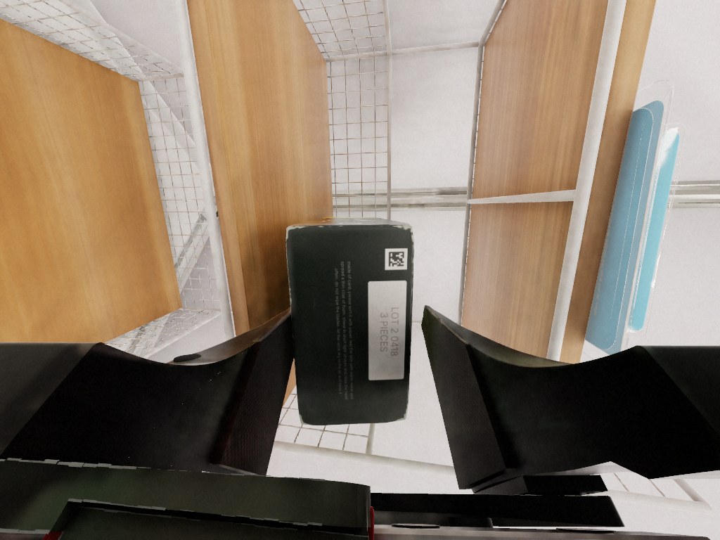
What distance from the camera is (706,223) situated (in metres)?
0.39

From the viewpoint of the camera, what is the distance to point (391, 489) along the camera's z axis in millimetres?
280

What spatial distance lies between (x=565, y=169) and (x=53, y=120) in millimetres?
405

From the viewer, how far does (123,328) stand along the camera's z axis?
30.1cm

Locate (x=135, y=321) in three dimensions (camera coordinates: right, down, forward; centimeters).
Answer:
(-27.4, 6.3, 31.4)

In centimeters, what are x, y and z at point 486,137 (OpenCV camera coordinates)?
(11.5, -12.1, 23.6)

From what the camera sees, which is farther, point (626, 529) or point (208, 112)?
point (626, 529)

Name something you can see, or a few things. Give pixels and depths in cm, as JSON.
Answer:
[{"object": "white wire shelf", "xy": [614, 15], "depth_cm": 8.7}]

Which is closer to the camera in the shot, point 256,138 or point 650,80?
point 256,138

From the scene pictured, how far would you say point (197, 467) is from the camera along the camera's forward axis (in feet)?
0.20

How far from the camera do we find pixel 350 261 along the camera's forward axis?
0.11m

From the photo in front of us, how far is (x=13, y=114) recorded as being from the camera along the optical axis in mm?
213

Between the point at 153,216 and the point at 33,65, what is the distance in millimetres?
156

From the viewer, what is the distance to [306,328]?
0.379 ft

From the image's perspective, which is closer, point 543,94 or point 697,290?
point 543,94

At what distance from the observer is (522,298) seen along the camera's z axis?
0.16m

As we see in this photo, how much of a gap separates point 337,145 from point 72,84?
11.48 inches

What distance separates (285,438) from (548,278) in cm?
33.4
